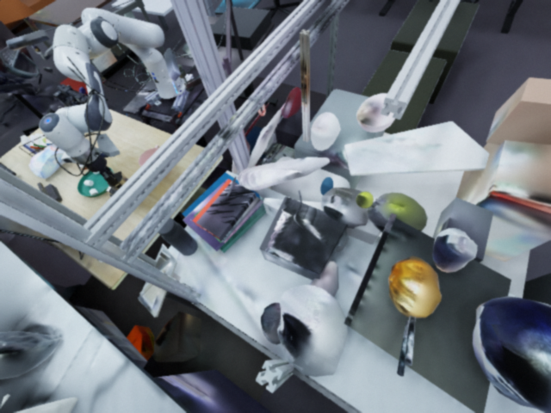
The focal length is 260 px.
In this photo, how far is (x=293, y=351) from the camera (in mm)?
828

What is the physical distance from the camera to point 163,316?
1690 millimetres

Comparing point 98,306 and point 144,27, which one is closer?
point 144,27

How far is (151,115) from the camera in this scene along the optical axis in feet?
5.337

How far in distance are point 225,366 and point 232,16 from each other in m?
2.068

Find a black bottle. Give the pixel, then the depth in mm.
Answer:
[187, 245], 1043 mm

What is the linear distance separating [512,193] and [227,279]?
41.66 inches

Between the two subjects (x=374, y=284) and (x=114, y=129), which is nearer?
(x=374, y=284)

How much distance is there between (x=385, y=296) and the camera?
697mm

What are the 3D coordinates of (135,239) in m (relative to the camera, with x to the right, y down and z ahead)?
(-0.337, 0.080, 0.626)

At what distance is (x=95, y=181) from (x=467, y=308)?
63.19 inches

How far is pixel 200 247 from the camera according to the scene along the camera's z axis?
113.0 centimetres

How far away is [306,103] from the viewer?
1.076m

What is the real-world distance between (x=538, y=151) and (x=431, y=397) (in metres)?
0.926

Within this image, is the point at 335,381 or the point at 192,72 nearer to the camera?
the point at 335,381

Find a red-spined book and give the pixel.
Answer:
[229, 210]

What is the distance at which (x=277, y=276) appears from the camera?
3.368ft

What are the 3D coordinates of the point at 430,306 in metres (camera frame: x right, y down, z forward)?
(0.376, 0.244, 0.632)

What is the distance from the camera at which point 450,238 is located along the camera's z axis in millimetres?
629
